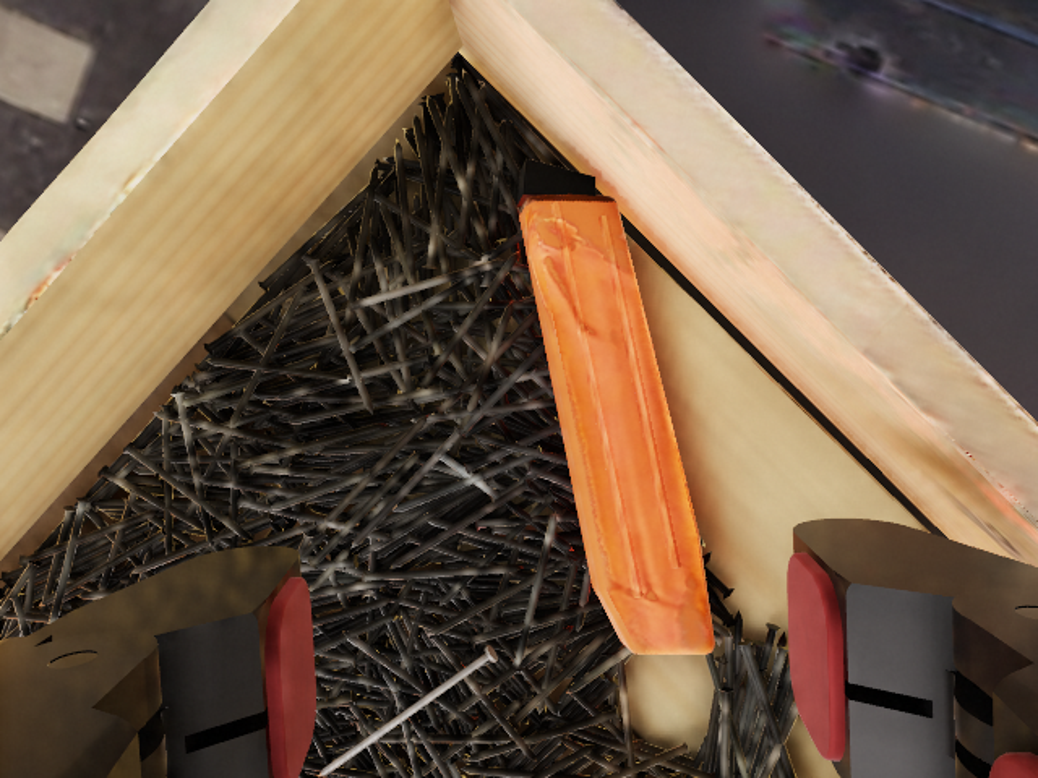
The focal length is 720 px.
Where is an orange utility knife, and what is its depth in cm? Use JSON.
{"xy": [647, 616], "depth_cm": 19.6}
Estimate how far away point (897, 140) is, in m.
0.232
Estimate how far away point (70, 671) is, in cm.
9.6
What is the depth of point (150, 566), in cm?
22.5
